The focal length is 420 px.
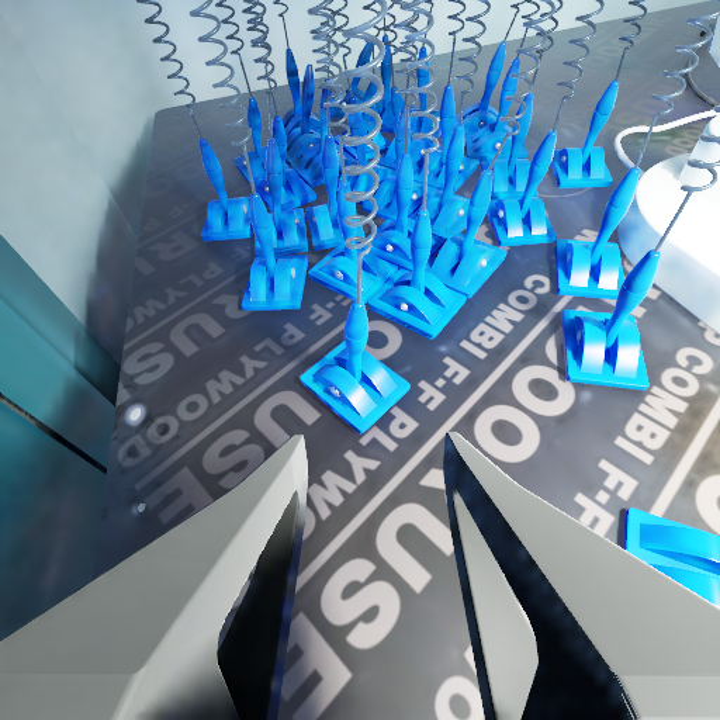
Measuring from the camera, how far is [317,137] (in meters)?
0.345

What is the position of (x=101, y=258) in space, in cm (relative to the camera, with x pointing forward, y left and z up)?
(45.6, 27.7, 10.9)

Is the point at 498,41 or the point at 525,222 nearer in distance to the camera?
the point at 525,222

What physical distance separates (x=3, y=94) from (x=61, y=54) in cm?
9.5

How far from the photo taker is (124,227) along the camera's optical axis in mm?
537

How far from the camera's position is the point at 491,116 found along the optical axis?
1.121 ft

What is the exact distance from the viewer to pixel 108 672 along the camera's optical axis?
0.135ft

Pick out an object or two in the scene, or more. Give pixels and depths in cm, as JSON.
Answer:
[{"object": "blue stand", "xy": [342, 384], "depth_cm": 19.5}]

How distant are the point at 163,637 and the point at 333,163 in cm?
25.3

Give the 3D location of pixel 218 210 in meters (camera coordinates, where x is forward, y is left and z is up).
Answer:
(0.293, 0.098, 0.103)

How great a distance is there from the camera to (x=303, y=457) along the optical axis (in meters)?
0.113

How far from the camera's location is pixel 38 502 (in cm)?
38.8

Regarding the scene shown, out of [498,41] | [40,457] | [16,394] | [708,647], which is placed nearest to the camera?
[708,647]

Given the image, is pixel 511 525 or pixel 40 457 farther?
pixel 40 457

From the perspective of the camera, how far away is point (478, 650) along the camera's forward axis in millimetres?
87

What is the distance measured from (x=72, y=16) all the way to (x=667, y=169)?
0.512m

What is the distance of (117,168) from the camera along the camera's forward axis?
0.500m

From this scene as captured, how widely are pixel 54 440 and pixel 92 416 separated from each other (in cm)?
3.4
